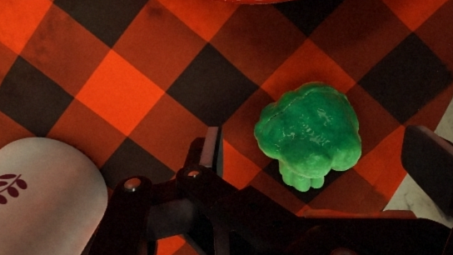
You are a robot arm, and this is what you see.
Distance of the spot at pixel (419, 25) from the gripper fingertips? Use a full sentence.
The spot at pixel (419, 25) is located 8.8 centimetres from the end effector's fingertips.
fingertips to the spot at pixel (27, 144), forward component along the approach axis only? Use a full sentence.
In the pointing direction, the distance still to close between the jaws and the spot at pixel (27, 144) is 2.1 centimetres.
What's the left-right separation from the fingertips to the spot at pixel (27, 144)? Use a full sentence.
The TCP must translate sideways to align with the spot at pixel (27, 144), by 16.5 centimetres to the left.
How far is the spot at pixel (27, 144) from the tool's pointing line, up or down, in the wrist camera image? Use a full sentence.
The up/down move of the end effector in its own frame that lines it up with the spot at pixel (27, 144) is 2.2 centimetres down.
